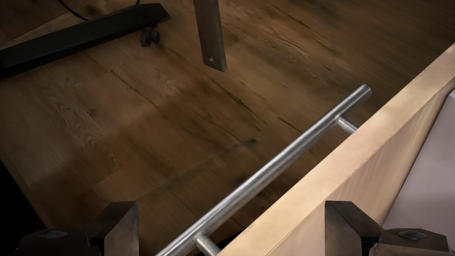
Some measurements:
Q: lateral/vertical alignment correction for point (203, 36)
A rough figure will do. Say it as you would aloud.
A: left: two centimetres; up: eight centimetres
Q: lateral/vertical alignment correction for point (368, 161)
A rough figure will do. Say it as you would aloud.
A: right: eight centimetres; up: zero centimetres
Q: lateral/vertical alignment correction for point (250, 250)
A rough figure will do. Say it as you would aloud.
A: right: one centimetre; down: four centimetres
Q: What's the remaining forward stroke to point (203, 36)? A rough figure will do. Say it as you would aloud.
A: fifteen centimetres
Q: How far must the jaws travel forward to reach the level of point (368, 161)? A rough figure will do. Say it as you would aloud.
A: fourteen centimetres
